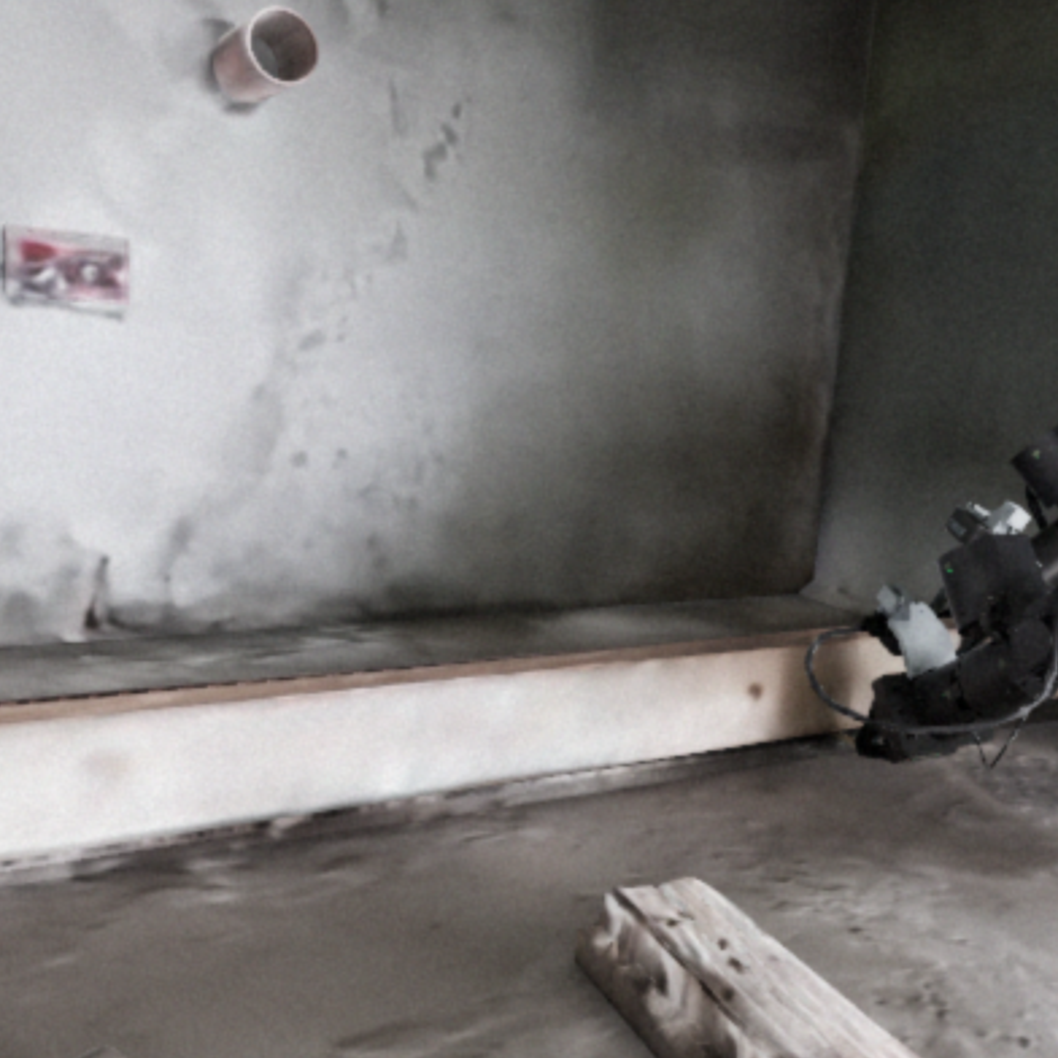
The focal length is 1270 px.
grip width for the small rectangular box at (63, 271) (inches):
2.5
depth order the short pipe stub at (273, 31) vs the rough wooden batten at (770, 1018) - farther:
short pipe stub
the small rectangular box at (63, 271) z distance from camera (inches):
47.0
